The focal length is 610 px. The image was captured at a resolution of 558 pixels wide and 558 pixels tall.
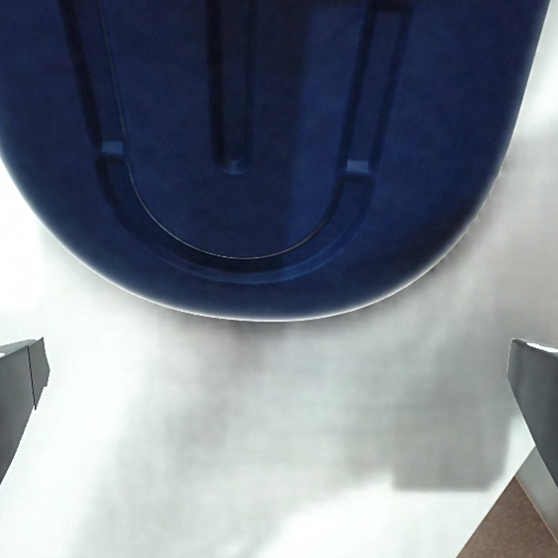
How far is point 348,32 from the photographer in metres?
0.089

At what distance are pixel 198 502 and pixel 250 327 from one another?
52mm

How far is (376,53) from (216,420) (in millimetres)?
102

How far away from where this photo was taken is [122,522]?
16.8 centimetres

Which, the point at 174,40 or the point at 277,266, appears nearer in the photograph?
the point at 174,40

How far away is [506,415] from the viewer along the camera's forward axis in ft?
0.526

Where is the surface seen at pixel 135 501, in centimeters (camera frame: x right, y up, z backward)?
(-3.9, -6.0, -16.6)

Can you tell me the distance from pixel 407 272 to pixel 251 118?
0.042 metres

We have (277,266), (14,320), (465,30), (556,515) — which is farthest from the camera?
(556,515)

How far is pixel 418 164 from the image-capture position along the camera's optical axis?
10.1cm

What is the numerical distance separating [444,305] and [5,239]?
0.353ft

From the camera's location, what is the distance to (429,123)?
97 mm

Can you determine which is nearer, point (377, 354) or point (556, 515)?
point (377, 354)

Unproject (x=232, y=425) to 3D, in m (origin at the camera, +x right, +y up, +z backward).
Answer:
(-0.012, -0.038, -0.160)

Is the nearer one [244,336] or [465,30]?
[465,30]

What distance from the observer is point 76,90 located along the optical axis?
0.323ft

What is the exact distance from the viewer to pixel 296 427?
0.161m

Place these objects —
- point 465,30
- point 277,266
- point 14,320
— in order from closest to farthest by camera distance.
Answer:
point 465,30, point 277,266, point 14,320

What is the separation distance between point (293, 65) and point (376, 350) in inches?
3.27

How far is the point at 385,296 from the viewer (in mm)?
125

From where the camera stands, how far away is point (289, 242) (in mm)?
113

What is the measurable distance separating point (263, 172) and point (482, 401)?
92mm

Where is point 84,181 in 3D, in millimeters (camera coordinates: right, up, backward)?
(-35, 17, -109)
